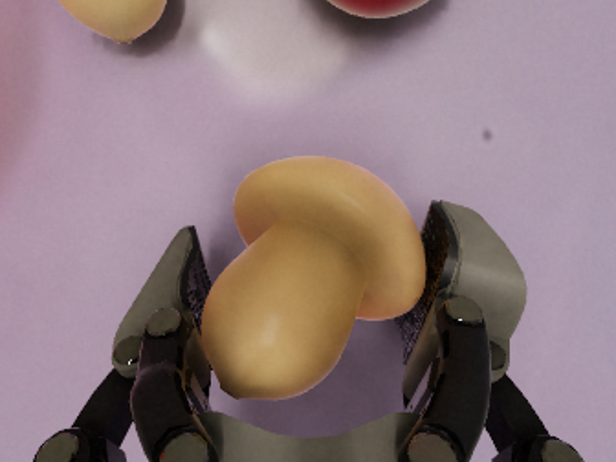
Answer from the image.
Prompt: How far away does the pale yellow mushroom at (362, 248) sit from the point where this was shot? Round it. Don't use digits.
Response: Ten centimetres

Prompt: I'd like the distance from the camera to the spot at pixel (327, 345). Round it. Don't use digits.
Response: Nine centimetres

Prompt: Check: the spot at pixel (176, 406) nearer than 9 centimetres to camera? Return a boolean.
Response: True

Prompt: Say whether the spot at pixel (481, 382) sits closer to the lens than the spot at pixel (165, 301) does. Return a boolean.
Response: True

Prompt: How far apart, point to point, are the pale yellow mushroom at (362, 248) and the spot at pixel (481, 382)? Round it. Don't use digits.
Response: Four centimetres

